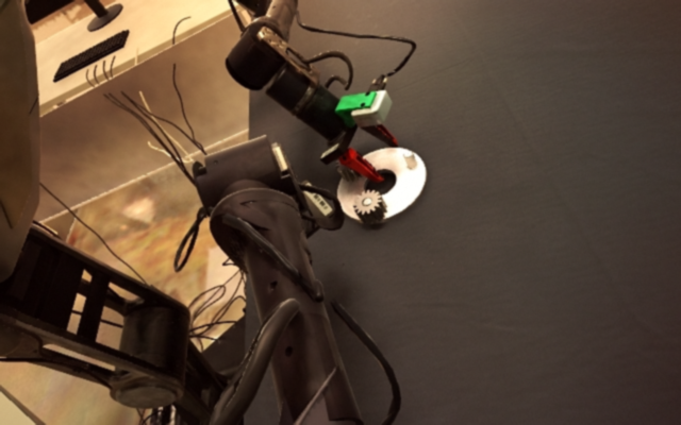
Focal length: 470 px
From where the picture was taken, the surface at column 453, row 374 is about 499 millimetres away.
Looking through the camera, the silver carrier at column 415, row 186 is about 663 millimetres away.
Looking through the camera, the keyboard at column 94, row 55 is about 1932 millimetres away.
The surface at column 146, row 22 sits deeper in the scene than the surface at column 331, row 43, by 972 millimetres.
